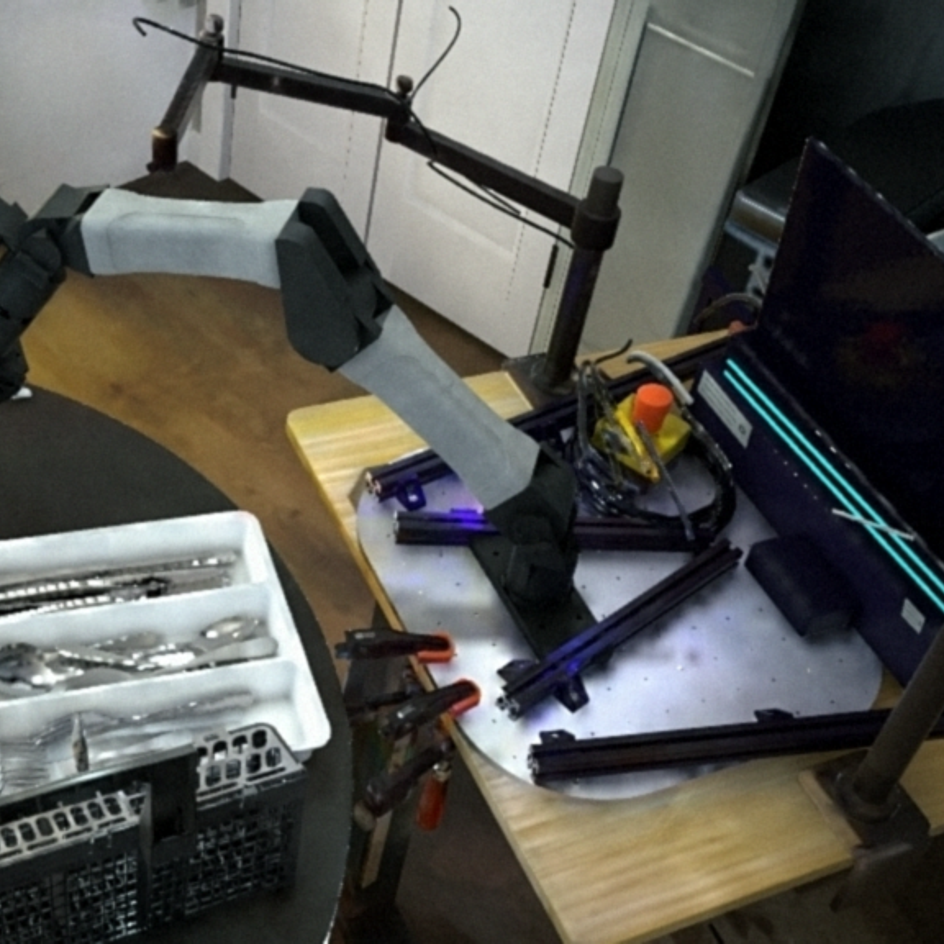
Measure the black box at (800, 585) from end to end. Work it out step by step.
Actual span: about 11.2 cm
Endpoints: (763, 539), (834, 627)
Span in pixels = sqrt((834 - 763)^2 + (627 - 539)^2) = 113 px
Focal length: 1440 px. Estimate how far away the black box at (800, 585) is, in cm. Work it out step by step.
Distance = focal length * actual span / span in pixels = 1440 * 11.2 / 113 = 142.7 cm
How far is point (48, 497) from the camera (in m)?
1.45
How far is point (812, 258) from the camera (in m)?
1.45
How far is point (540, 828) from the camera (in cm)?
123.3
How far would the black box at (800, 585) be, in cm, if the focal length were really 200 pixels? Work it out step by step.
Distance = focal length * actual span / span in pixels = 200 * 11.2 / 113 = 19.8 cm
